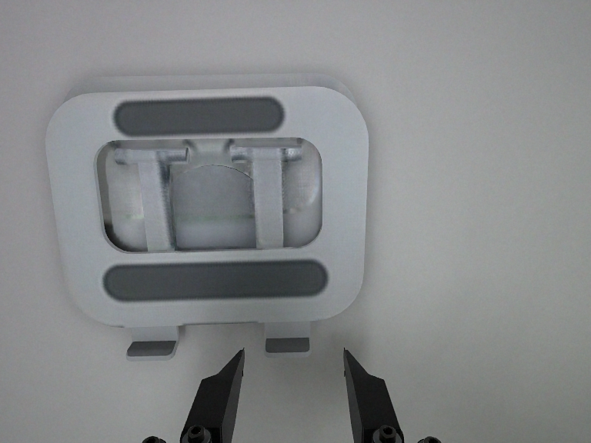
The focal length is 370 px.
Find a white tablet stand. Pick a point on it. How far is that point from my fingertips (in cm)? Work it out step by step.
Where the fingertips would meet: pixel (293, 350), depth ≈ 18.4 cm
White tablet stand: pixel (183, 164), depth ≈ 19.0 cm
Forward = object depth - fingertip depth = 19.0 - 18.4 = 0.6 cm
Right of the fingertips ≈ -5.6 cm
Down from the fingertips ≈ -9.2 cm
Distance = √(forward² + right² + down²) = √(0.6² + (-5.6)² + (-9.2)²) = 10.8 cm
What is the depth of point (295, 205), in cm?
19.6
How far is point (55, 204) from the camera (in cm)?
18.1
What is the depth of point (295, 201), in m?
0.195
